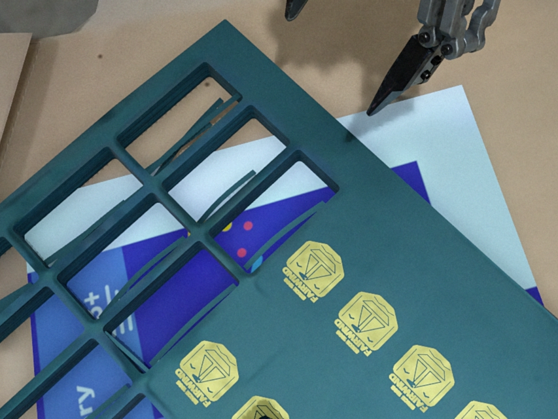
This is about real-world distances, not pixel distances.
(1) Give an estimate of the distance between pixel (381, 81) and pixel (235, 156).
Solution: 0.118 m.
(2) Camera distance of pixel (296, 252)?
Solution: 0.513 m.
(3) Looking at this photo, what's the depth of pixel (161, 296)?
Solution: 0.531 m.
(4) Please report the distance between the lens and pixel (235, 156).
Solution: 0.559 m.
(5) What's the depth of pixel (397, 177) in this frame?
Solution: 0.525 m.
